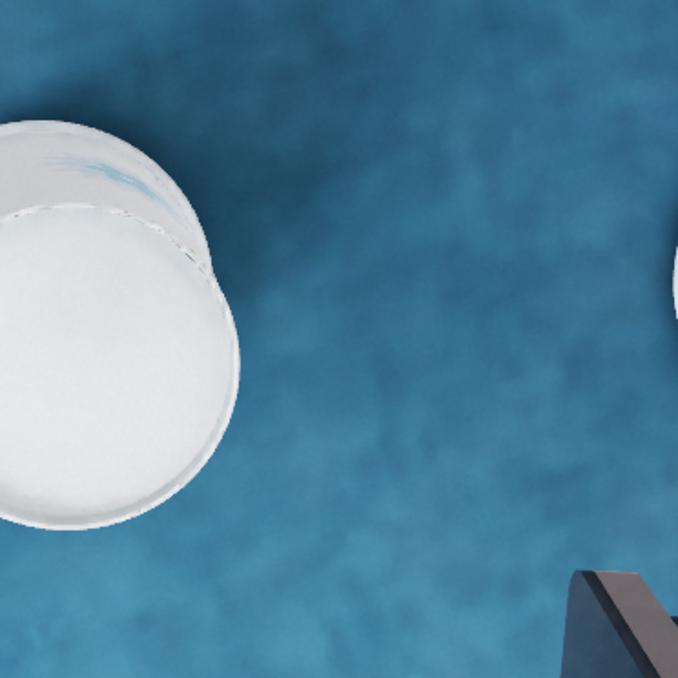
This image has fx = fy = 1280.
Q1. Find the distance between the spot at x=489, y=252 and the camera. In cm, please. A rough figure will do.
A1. About 31 cm

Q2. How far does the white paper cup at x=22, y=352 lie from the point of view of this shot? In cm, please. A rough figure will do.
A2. About 20 cm

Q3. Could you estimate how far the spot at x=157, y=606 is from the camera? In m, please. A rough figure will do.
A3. About 0.30 m

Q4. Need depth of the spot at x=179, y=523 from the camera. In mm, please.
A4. About 299 mm

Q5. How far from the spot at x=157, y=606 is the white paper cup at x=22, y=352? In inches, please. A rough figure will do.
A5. About 5 in

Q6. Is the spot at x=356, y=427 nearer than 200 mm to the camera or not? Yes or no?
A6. No

